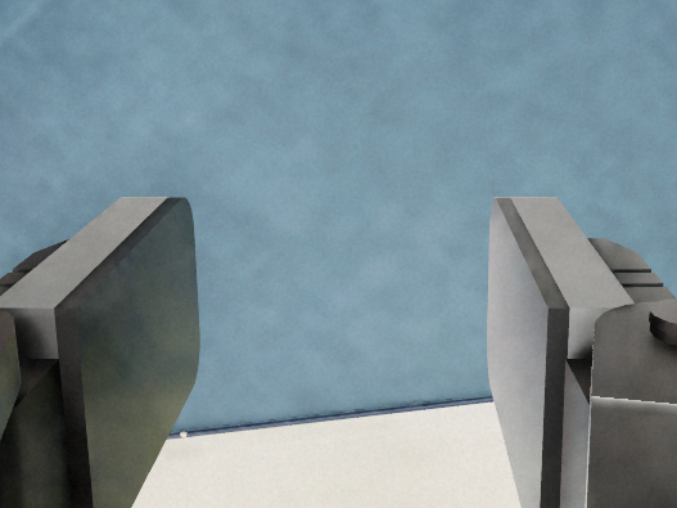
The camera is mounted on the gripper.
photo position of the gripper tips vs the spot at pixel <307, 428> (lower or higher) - Higher.
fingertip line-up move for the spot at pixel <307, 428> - 2.2 centimeters to the left and 10.9 centimeters down.
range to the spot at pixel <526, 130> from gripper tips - 18.4 centimeters.
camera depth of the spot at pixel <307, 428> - 30.2 centimeters.
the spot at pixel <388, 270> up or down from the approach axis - Down.
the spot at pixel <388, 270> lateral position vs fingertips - 0.3 centimeters to the right.
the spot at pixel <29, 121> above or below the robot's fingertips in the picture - Above.
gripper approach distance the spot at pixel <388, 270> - 17.9 centimeters.
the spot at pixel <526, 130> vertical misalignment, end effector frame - 1.4 centimeters down.
